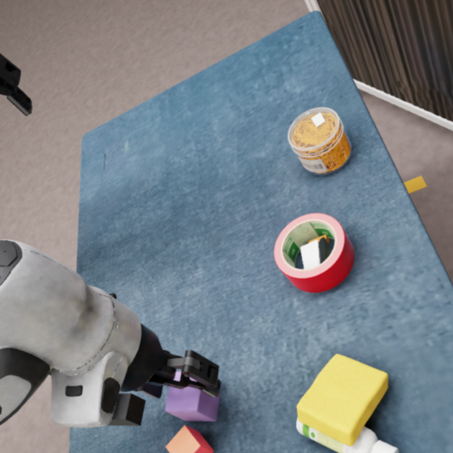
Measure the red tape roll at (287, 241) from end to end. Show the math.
Actual size ≈ 11.0 cm
Endpoints: (291, 221), (338, 284)
Apparent size = √((338 - 291)² + (284 - 221)²) = 79 px
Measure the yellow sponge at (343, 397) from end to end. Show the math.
Actual size ≈ 7.1 cm
Endpoints: (314, 380), (371, 414)
Apparent size = √((371 - 314)² + (414 - 380)²) = 66 px
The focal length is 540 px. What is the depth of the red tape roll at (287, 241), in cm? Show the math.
Depth = focal length × actual size / apparent size = 540 × 11.0 / 79 = 75.2 cm
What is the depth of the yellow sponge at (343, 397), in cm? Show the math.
Depth = focal length × actual size / apparent size = 540 × 7.1 / 66 = 58.1 cm
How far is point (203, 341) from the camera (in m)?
0.784
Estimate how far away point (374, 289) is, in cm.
70.3
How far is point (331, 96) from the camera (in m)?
0.923
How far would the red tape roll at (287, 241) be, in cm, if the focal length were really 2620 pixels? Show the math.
Depth = focal length × actual size / apparent size = 2620 × 11.0 / 79 = 364.8 cm
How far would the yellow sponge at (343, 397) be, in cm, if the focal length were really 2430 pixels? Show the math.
Depth = focal length × actual size / apparent size = 2430 × 7.1 / 66 = 261.4 cm
